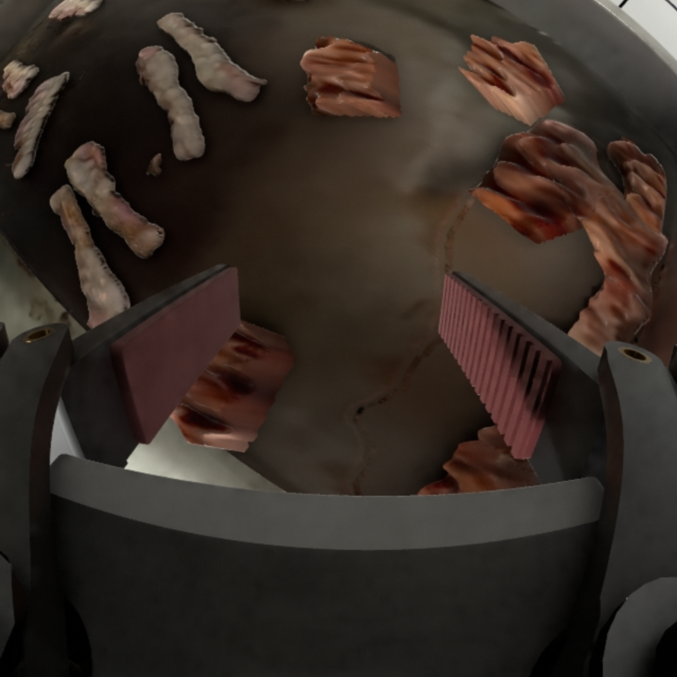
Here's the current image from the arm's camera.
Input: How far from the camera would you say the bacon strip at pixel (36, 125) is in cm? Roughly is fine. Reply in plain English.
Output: Approximately 21 cm.
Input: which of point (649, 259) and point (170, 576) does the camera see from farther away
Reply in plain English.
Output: Point (649, 259) is more distant.
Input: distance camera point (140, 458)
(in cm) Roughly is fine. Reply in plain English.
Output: 23 cm, roughly.
